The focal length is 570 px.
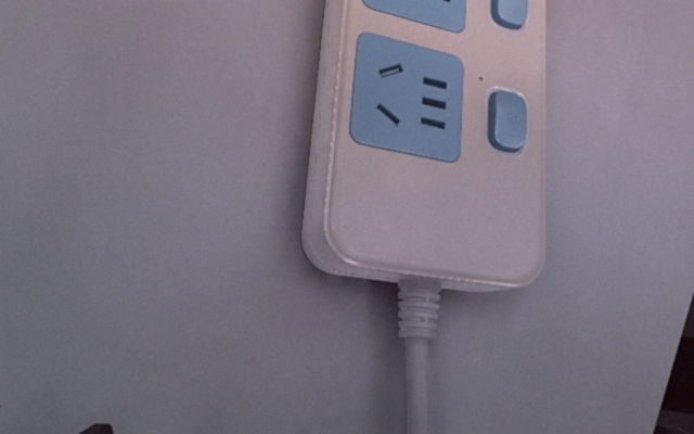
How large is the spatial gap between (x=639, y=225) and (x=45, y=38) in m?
0.21

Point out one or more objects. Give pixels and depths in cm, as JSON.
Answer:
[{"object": "white power strip", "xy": [383, 188], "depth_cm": 15.5}]

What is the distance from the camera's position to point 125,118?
16.4 centimetres

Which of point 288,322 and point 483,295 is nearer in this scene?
point 288,322

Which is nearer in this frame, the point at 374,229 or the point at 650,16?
the point at 374,229

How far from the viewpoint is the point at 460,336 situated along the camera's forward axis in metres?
0.19

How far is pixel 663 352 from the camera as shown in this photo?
8.35 inches

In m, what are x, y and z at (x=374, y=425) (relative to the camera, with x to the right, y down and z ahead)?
(0.008, 0.063, 0.171)

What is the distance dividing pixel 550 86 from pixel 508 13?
5.1 cm

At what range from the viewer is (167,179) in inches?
6.48

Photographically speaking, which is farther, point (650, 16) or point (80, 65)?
point (650, 16)

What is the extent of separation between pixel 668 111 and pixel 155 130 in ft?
0.67

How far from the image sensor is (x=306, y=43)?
18.8 cm

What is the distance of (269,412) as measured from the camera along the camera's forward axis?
0.529ft

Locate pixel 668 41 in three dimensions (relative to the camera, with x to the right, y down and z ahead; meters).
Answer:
(0.139, -0.076, 0.246)

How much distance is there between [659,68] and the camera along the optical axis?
24.1 centimetres

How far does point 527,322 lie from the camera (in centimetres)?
19.5

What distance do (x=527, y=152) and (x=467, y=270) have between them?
4.3cm
